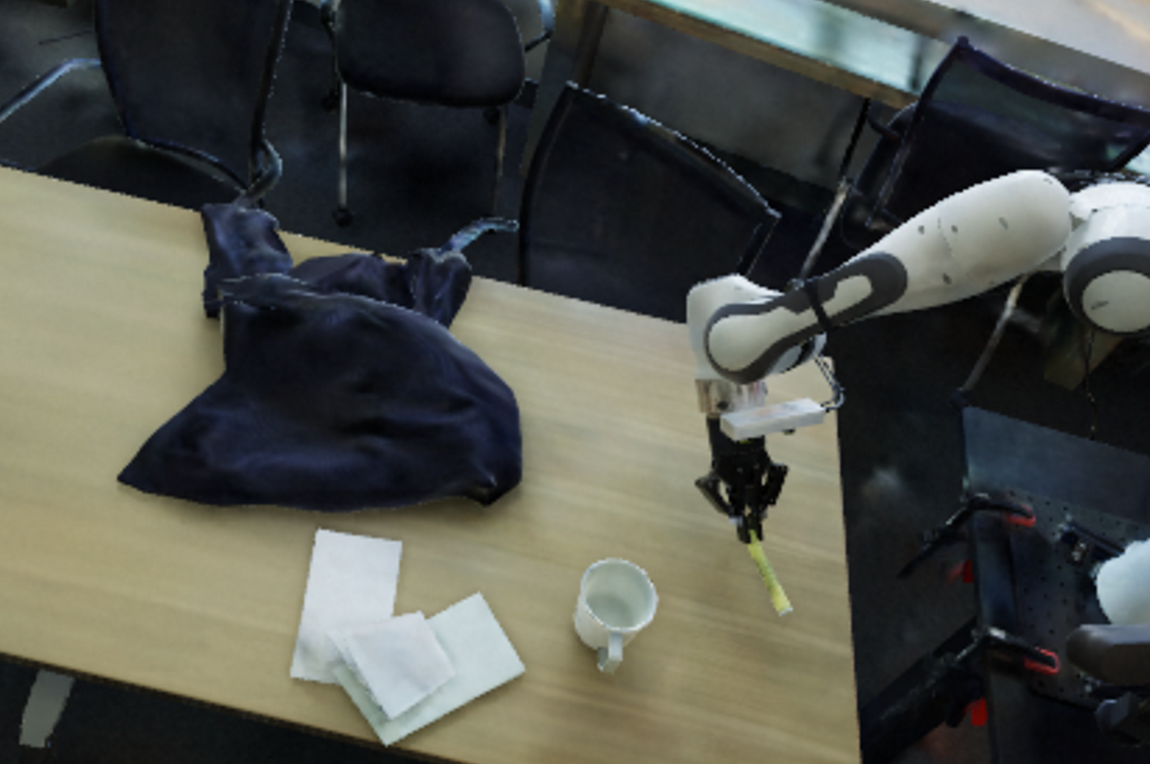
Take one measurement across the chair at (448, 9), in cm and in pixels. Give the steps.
Actual size ≈ 56.5 cm
Edge pixels: (320, 9), (552, 9)
Size in the image = 552 − 320 = 232 px
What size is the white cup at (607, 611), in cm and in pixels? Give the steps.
Actual size ≈ 11.3 cm
Edge pixels: (586, 641), (639, 567)
Size in the image = √((639 − 586)² + (641 − 567)²) = 91 px
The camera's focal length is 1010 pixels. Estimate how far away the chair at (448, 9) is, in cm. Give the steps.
Depth = focal length × actual size ÷ size in the image = 1010 × 56.5 ÷ 232 = 246.0 cm
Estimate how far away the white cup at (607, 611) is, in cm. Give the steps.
Depth = focal length × actual size ÷ size in the image = 1010 × 11.3 ÷ 91 = 125.4 cm
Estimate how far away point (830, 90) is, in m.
2.782
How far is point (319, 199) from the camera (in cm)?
280.4
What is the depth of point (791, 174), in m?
3.008
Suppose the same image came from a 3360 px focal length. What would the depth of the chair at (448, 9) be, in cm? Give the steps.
Depth = focal length × actual size ÷ size in the image = 3360 × 56.5 ÷ 232 = 818.3 cm
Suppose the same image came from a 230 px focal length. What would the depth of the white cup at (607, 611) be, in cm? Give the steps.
Depth = focal length × actual size ÷ size in the image = 230 × 11.3 ÷ 91 = 28.6 cm
